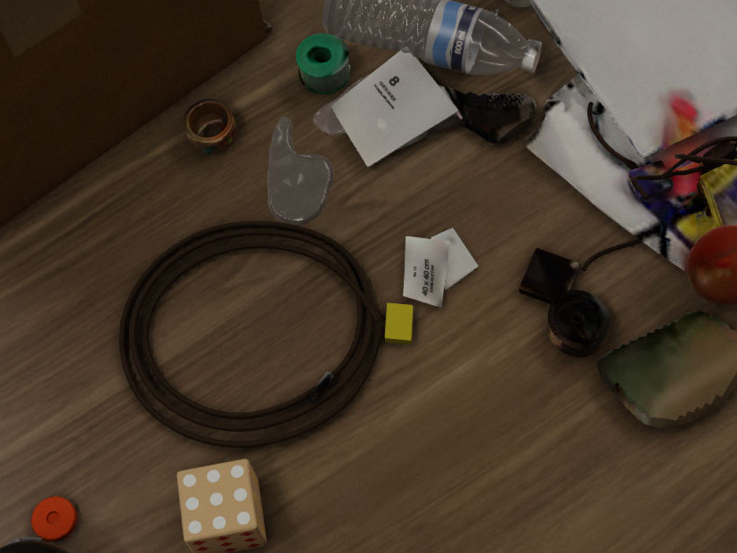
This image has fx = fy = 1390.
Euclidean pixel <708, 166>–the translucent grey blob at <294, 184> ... 0.37 m.
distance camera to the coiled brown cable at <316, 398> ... 1.15 m.
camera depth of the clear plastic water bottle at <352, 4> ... 1.26 m.
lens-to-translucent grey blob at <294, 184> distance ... 1.25 m.
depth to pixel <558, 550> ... 1.11 m.
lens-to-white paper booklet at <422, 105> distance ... 1.26 m.
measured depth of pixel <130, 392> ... 1.19 m.
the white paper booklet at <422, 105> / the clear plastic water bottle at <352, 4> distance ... 0.11 m.
